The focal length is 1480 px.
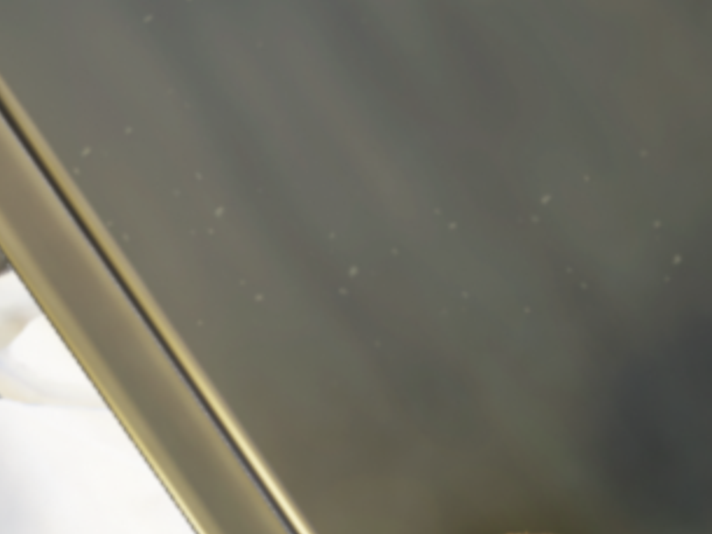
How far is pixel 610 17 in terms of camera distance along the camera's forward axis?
0.290m

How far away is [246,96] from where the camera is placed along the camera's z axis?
0.970 ft

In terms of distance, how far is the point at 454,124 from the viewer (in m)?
0.292

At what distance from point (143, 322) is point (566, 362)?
0.085 m

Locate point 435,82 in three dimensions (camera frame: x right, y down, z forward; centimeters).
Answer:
(1.6, -3.7, 29.3)

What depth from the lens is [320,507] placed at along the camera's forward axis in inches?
11.55

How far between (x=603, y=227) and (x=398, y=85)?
0.050m

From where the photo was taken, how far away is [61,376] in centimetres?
64.5

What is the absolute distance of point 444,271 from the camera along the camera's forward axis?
29.2 cm

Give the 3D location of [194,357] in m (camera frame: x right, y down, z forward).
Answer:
(-0.031, 0.018, 0.296)

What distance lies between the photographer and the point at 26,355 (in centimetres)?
65.0

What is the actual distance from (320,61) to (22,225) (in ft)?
0.224

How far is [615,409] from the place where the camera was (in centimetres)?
28.9

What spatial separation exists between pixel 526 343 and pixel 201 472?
7.0cm

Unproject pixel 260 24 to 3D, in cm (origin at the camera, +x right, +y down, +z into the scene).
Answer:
(-1.9, -4.8, 29.6)

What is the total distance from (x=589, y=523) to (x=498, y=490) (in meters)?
0.019

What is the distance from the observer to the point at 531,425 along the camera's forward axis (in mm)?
290

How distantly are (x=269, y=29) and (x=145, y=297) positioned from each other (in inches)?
2.30
